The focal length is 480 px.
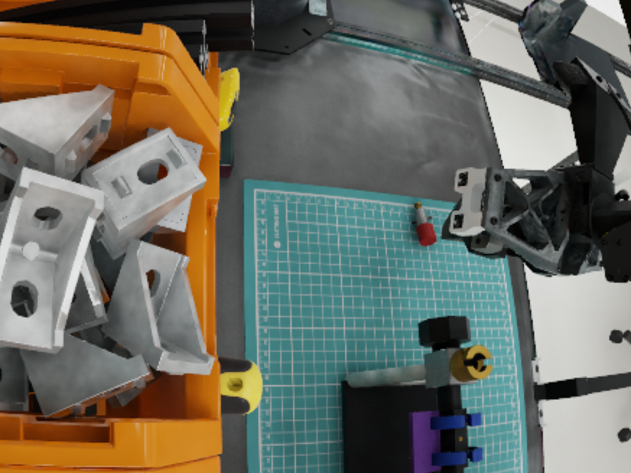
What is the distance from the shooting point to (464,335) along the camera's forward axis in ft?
1.108

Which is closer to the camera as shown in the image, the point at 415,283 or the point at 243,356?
the point at 243,356

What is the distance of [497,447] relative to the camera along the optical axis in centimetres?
43.5

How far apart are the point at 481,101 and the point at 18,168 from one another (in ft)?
2.002

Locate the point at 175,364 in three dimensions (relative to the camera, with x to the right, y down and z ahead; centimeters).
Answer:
(-3.5, 3.2, 11.3)

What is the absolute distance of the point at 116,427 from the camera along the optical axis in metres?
0.086

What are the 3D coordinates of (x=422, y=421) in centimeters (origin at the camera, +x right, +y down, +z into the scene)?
(7.6, 12.7, 31.2)

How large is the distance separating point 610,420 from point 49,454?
1864 millimetres

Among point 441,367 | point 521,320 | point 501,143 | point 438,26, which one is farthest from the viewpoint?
point 501,143

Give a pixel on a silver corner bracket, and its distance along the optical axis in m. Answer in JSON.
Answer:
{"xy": [153, 325], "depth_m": 0.115}

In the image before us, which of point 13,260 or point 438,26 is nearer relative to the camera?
point 13,260

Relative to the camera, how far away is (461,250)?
19.78 inches

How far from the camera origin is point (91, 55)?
113 millimetres

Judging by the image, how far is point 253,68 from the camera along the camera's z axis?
19.92 inches

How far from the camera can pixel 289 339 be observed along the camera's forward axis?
406mm

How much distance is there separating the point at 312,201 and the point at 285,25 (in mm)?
214

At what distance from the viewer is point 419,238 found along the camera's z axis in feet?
1.559

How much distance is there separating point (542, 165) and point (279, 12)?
1551mm
